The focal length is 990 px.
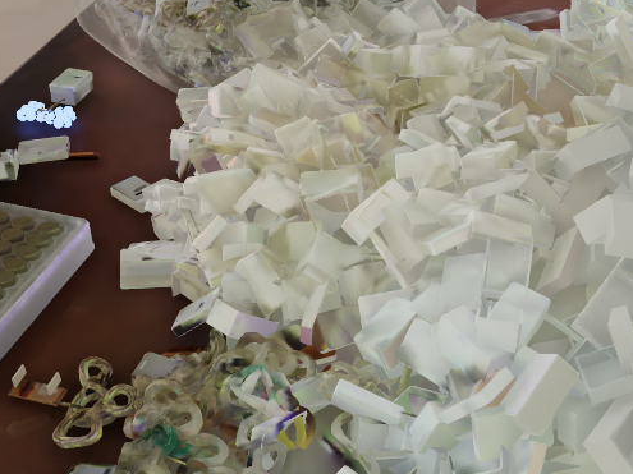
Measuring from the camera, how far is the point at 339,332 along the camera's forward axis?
445mm

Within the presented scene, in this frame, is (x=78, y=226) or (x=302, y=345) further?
(x=78, y=226)

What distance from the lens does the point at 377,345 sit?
392 mm

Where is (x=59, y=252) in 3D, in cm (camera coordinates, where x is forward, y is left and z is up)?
(49.6, 12.8, -0.8)

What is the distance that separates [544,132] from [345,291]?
0.429ft

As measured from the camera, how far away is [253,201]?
0.486 m

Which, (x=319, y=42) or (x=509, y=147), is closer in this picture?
(x=509, y=147)

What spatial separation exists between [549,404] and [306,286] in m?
0.138

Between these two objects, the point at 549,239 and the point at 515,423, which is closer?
the point at 515,423

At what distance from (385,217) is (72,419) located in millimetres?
155

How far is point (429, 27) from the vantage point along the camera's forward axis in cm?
59.1

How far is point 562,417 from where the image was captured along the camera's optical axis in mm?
354

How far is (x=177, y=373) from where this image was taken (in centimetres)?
43.6

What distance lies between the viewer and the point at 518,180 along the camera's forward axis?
0.423m

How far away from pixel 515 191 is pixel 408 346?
0.093 metres

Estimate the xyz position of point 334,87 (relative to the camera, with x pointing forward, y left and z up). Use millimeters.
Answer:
(536, -10, 81)

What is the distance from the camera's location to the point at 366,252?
0.464m
